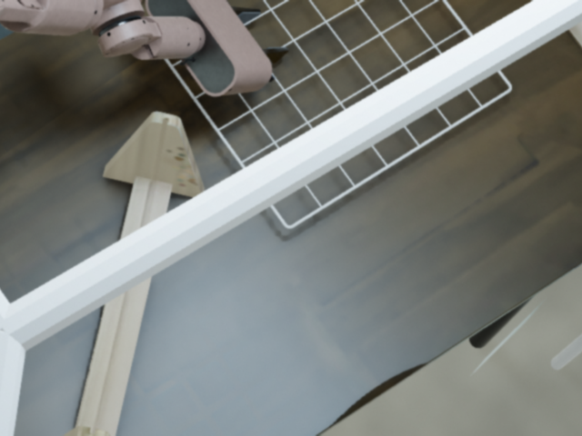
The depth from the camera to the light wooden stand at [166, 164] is 1.82 m.
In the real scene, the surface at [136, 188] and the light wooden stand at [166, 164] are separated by 0.06 m, point to point.
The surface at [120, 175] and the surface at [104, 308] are 0.17 m apart.
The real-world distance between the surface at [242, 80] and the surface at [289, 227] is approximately 0.19 m.
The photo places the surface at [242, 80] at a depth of 1.79 m.
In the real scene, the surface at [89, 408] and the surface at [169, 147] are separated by 0.31 m, point to point.
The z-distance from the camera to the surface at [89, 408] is 1.77 m.
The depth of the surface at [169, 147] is 1.77 m.
